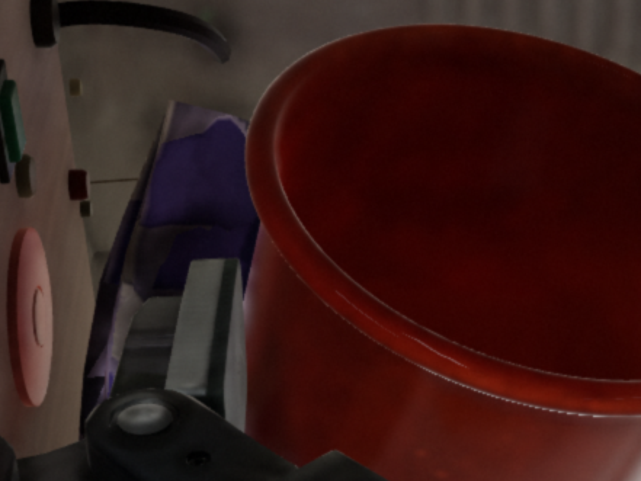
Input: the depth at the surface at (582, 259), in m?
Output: 0.23 meters from the camera.
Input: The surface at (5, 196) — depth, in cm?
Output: Somewhere near 24 centimeters.
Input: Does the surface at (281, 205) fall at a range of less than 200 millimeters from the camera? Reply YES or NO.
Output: YES
